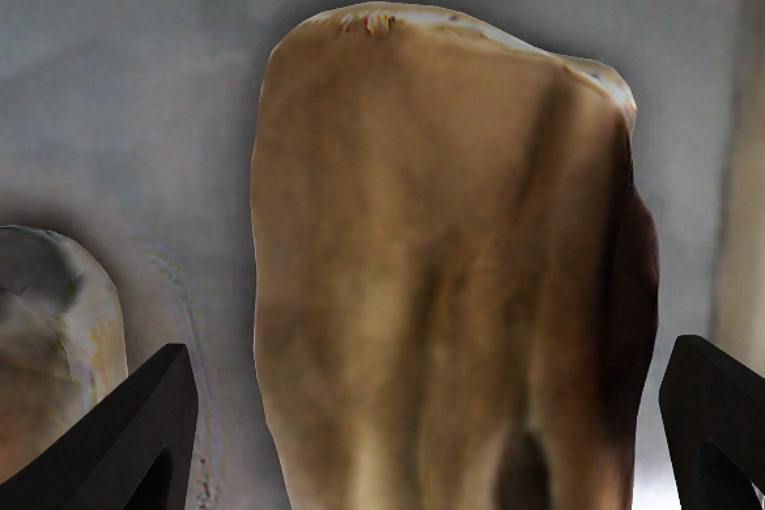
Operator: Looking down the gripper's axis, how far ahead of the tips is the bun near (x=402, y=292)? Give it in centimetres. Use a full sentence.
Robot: Ignoring sideways offset, the bun near (x=402, y=292) is ahead of the fingertips along the gripper's pointing direction by 0.6 cm.
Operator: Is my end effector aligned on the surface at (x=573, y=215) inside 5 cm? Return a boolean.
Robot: True
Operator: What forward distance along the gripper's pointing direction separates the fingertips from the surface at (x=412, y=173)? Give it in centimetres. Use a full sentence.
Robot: In the gripper's forward direction, the gap from the tips to the surface at (x=412, y=173) measures 1.3 cm.
